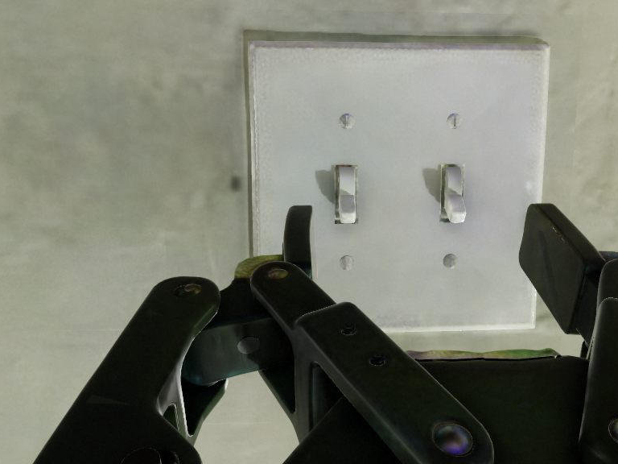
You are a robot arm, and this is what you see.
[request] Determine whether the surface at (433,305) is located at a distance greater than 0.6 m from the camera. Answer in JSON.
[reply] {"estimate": false}
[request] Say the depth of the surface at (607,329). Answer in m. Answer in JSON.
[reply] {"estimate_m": 0.091}
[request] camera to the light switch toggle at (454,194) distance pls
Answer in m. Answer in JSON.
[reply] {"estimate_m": 0.227}
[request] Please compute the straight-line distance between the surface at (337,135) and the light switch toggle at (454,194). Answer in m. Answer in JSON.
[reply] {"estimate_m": 0.056}
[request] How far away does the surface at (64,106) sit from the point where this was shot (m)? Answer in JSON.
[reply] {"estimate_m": 0.229}
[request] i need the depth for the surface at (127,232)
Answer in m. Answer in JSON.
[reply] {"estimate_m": 0.237}
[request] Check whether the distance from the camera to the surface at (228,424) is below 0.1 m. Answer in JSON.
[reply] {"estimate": false}
